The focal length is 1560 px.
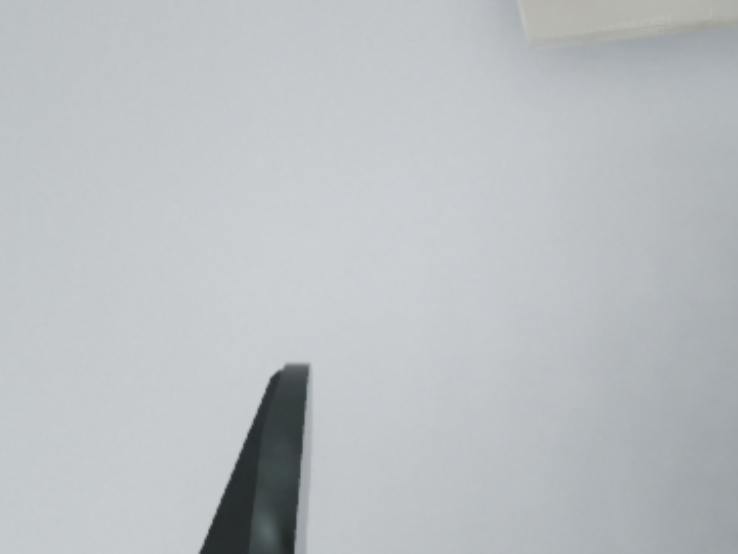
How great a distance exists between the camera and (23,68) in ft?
0.715

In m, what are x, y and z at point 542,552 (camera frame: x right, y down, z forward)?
(0.023, 0.037, 0.208)

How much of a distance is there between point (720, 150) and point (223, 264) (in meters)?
0.070

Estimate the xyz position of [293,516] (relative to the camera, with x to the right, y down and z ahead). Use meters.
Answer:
(-0.005, 0.014, 0.095)

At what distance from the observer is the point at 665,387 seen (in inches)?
8.25

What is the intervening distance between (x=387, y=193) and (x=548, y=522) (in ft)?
0.162

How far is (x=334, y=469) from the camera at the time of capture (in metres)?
0.211

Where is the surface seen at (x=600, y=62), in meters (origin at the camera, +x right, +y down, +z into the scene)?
(0.032, -0.030, 0.214)

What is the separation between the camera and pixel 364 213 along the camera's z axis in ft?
0.701

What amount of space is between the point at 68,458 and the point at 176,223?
0.035m

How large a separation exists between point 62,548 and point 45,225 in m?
0.044

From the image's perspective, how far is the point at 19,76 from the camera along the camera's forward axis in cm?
21.8

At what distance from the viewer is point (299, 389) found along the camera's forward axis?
0.343ft

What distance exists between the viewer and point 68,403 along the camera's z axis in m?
0.213

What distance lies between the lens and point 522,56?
0.215 metres

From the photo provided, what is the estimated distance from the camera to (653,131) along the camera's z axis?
0.698ft
